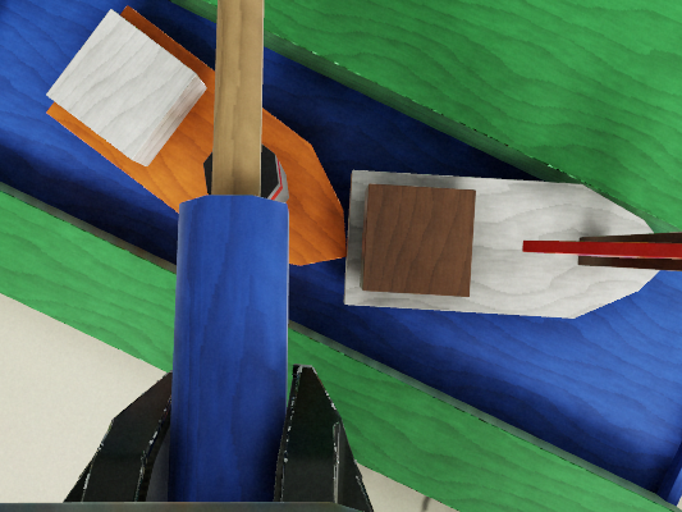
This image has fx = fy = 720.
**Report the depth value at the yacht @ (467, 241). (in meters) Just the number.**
0.187

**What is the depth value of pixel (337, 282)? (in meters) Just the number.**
0.221

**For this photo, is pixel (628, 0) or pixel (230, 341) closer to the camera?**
pixel (230, 341)

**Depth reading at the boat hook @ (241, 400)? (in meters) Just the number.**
0.109

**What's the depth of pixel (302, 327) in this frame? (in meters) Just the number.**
0.217

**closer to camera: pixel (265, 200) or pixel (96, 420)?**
pixel (265, 200)

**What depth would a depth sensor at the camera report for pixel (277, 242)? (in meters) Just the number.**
0.117

